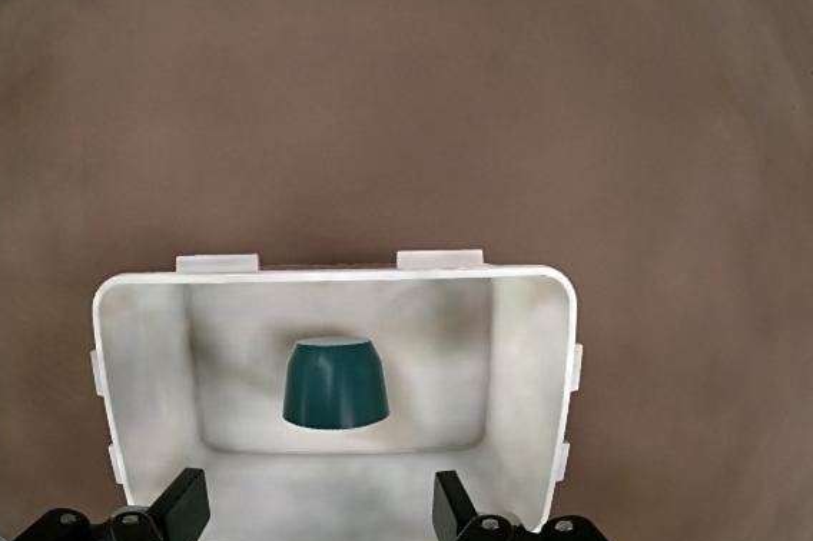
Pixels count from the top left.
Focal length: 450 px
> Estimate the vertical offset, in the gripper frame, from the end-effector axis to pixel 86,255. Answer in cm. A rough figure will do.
Move 9 cm up.
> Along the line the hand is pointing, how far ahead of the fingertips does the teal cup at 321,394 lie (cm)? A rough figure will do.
Estimated 8 cm.
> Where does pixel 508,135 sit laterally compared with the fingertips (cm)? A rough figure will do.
Looks like 12 cm to the right.
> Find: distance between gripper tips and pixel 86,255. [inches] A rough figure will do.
Around 9 in, I'd say.
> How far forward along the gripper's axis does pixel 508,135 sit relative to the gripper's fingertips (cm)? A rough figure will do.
That'd be 12 cm.
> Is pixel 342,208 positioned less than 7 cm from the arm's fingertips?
no
